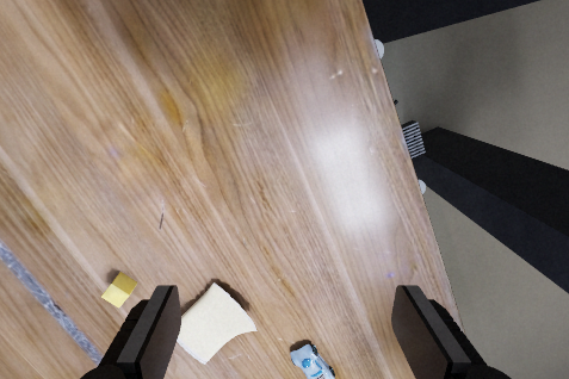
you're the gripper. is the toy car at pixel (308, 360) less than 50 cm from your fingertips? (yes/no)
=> Yes.
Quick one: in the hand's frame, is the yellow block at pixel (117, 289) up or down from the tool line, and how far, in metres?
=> Go 0.149 m down.
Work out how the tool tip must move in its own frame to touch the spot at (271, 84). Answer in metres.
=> It's 0.006 m to the left, 0.075 m up and 0.218 m forward in the gripper's frame.
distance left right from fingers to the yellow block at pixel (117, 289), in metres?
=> Approximately 0.184 m to the left.
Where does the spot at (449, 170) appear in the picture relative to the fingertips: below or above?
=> The spot at (449, 170) appears above the fingertips in the picture.
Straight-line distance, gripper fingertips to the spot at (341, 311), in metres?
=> It measures 0.305 m.
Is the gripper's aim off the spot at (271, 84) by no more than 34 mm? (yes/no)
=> No.
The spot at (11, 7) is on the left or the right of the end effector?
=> Confirmed: left.
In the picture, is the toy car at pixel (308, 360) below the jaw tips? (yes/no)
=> Yes.
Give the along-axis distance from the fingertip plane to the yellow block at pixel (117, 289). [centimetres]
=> 19.6 cm along the approach axis.
